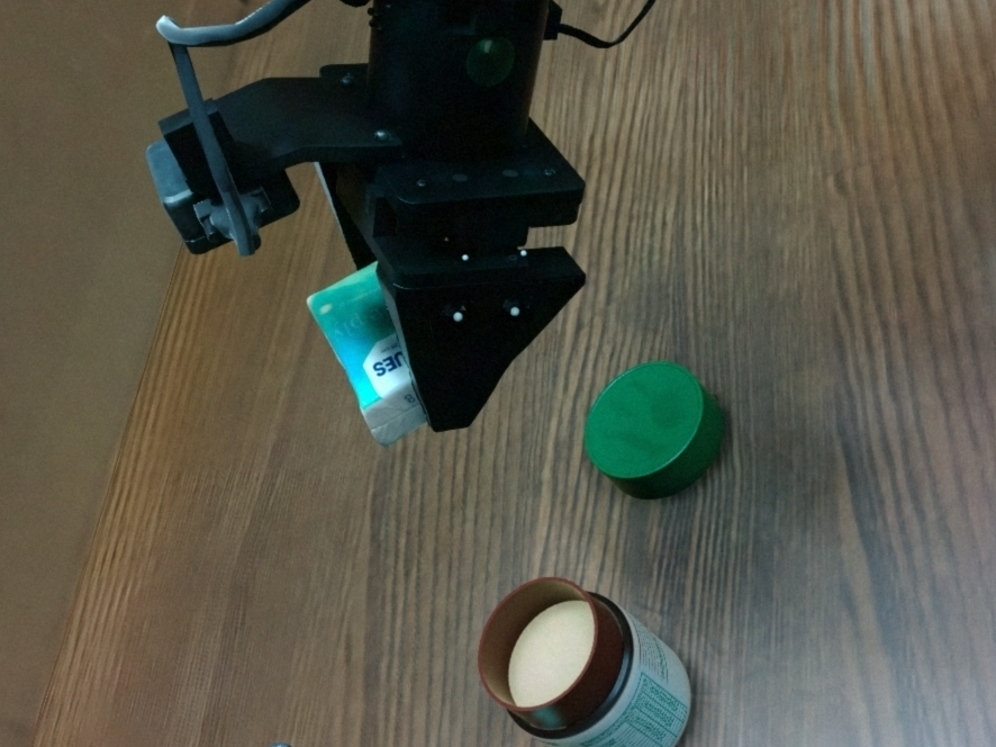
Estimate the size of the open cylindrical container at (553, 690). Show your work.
Actual span: about 9.8 cm
Opposite edges: (491, 614), (678, 740)
Apparent span = sqrt((678 - 491)^2 + (740 - 614)^2) = 225 px
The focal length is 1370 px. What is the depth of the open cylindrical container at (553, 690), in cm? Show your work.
Depth = focal length * actual span / apparent span = 1370 * 9.8 / 225 = 59.7 cm
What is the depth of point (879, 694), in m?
0.565
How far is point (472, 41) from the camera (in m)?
0.428
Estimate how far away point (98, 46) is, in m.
1.060
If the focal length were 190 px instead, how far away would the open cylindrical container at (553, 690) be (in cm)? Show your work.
Depth = focal length * actual span / apparent span = 190 * 9.8 / 225 = 8.3 cm
